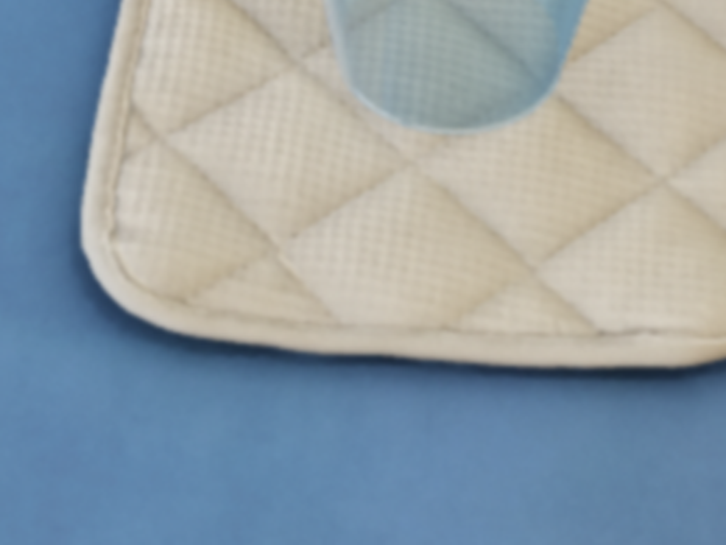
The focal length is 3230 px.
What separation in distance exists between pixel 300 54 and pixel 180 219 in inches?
3.16

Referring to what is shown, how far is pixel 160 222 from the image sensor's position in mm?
933

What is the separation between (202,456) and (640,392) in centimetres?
12.5

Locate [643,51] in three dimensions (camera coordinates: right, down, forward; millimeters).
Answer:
(86, -68, 991)

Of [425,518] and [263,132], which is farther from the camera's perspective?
[263,132]

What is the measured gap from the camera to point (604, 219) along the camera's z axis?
0.951 meters

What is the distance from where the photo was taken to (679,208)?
0.952 meters

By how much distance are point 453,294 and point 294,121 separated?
0.260 ft

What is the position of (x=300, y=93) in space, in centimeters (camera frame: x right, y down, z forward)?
(-1.9, -5.4, 97.4)

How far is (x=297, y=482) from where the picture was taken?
893mm

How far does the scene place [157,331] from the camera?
0.927m

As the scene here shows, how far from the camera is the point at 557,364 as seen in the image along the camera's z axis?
913 mm

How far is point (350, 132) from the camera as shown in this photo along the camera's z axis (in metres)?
0.966

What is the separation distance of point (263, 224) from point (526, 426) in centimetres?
9.9

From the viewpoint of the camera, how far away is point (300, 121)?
37.95 inches
